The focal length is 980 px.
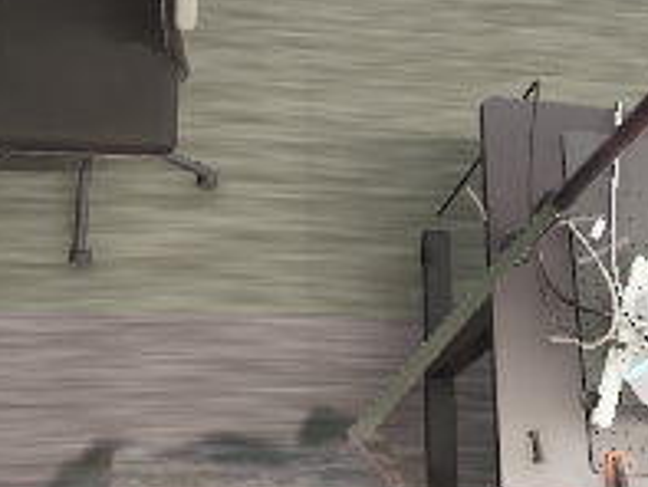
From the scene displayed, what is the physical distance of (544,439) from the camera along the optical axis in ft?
5.320

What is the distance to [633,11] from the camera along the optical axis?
2832mm

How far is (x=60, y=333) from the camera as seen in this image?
7.449 feet

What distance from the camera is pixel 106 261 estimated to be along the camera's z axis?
234.2cm

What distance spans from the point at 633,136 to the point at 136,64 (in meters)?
1.111

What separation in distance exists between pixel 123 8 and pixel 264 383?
35.51 inches

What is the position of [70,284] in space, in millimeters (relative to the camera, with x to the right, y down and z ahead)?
(-583, 88, 2311)

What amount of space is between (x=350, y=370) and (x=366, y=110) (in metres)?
0.693

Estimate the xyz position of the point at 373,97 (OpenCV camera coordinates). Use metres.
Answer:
(0.135, -0.397, 2.600)

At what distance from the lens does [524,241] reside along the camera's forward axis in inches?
58.62

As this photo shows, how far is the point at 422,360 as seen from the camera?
140.4cm

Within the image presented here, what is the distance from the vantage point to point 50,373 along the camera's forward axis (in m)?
2.239

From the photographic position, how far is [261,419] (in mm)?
2274

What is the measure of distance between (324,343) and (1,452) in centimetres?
73.7

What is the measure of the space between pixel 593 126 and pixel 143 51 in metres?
0.929

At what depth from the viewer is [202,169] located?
7.764ft

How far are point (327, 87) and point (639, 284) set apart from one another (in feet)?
3.788

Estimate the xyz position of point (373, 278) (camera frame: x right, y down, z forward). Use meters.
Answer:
(0.124, 0.078, 2.427)
